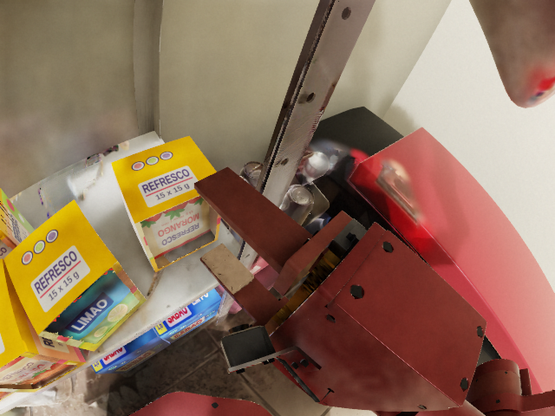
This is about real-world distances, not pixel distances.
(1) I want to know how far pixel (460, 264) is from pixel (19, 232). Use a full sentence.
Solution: A string stretched from pixel (460, 264) to pixel (19, 232) would measure 30.2 inches.
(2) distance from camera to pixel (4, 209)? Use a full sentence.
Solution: The distance between the lens and pixel (4, 209) is 5.9 inches.
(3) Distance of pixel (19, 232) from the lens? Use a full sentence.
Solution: Looking through the camera, pixel (19, 232) is about 6.8 inches away.
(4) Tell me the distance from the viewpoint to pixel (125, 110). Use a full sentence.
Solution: The photo places pixel (125, 110) at a depth of 13.0 inches.
